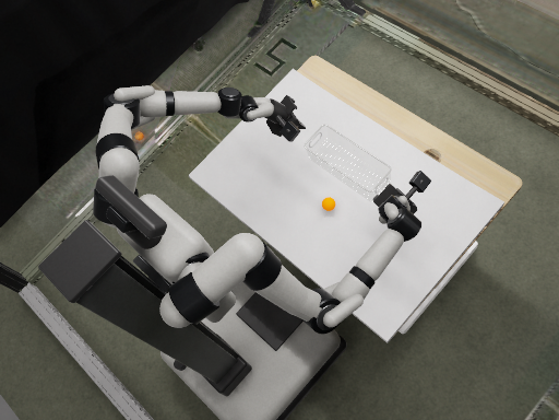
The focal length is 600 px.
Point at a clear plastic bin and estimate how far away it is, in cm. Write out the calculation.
Position in the image: (339, 151)
Edge pixels: (337, 178), (359, 146)
Size in the image = √((359 - 337)² + (178 - 146)²) = 39 px
Actual size ≈ 11.1 cm
Depth = focal length · actual size / size in the image = 600 · 11.1 / 39 = 170.8 cm
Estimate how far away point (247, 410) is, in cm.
196.8
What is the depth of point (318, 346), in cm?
201.2
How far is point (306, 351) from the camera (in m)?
2.012
